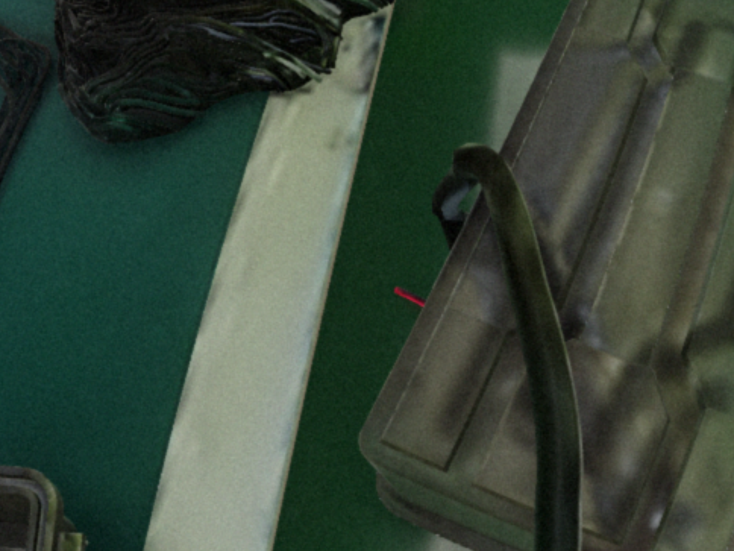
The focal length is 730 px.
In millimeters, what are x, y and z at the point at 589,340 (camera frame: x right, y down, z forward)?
(47, 15, 151)

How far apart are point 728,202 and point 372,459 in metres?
0.101

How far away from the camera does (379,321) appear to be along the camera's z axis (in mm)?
249

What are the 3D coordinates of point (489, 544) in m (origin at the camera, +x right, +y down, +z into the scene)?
(0.035, 0.080, 0.206)

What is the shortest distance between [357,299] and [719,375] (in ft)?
0.447

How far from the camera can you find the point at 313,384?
0.244 m

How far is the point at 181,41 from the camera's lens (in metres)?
0.273

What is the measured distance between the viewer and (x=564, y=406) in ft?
0.404

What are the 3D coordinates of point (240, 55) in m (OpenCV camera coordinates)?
(-0.050, -0.085, 0.275)

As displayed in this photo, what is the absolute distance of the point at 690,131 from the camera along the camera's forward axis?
0.546 feet

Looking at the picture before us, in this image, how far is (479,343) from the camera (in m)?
0.155

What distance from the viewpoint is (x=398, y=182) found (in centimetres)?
26.9

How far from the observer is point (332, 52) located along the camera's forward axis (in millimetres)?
286

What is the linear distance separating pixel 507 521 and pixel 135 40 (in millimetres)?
230

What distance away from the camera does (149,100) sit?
27.4 centimetres

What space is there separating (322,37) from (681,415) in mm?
211
